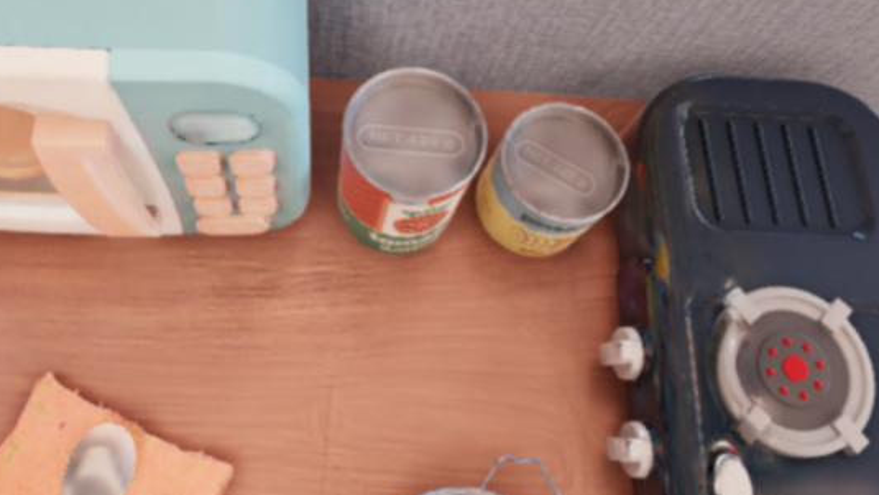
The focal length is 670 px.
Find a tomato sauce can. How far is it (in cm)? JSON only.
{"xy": [381, 194], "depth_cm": 29.9}
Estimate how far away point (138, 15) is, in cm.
22.5
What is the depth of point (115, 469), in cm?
31.7
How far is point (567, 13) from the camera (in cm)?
35.2
